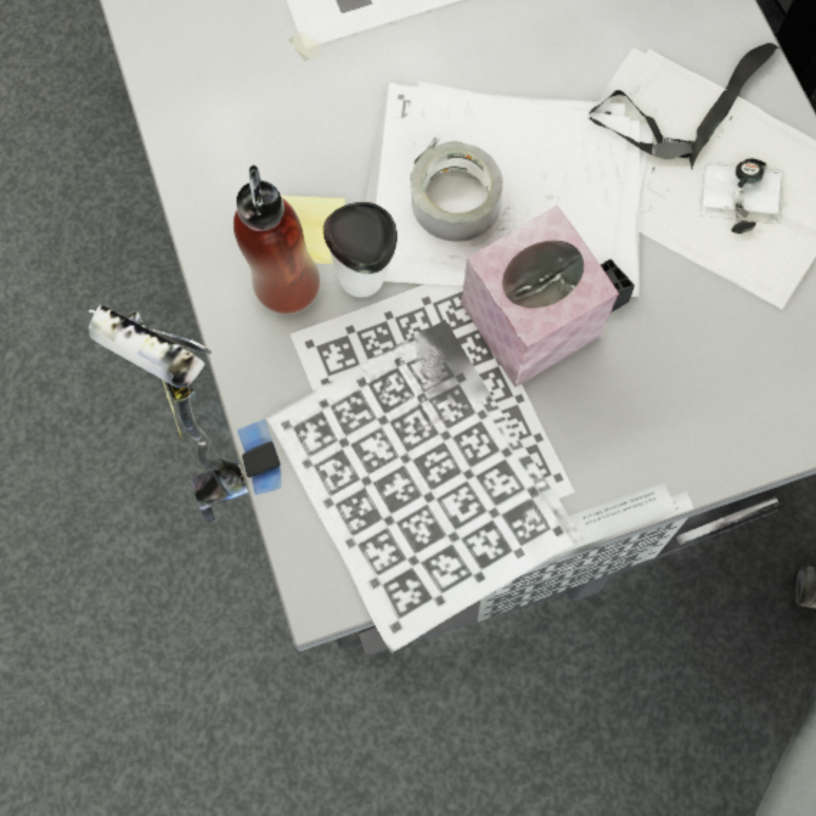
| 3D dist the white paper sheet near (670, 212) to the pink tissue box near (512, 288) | 0.3m |
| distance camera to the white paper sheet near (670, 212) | 1.5m |
